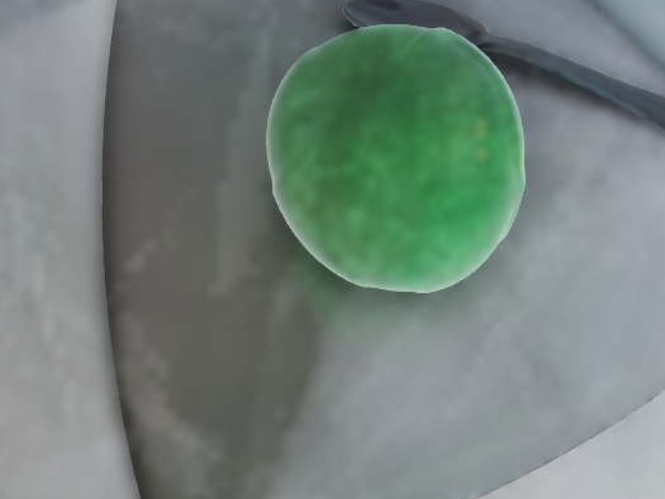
Give me the depth of the black utensil at pixel (383, 7). Measure in inches. 7.3 inches.
Now find how far the point at (319, 498) is from the black utensil at pixel (383, 7). Measure in inches. 7.3 inches.
More than 10 inches between the camera and the point at (200, 134)? Nope.
